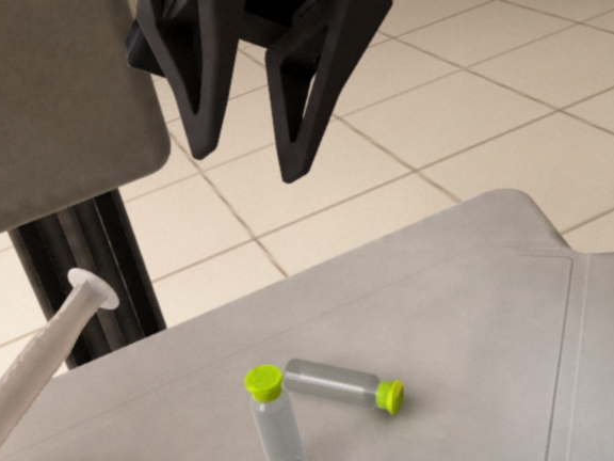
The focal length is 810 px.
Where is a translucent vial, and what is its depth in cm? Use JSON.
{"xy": [338, 390], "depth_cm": 42.0}
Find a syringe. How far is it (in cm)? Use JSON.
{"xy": [52, 350], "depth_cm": 27.1}
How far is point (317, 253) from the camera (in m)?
1.819
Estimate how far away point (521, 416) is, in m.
0.396
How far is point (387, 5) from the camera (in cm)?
30.6
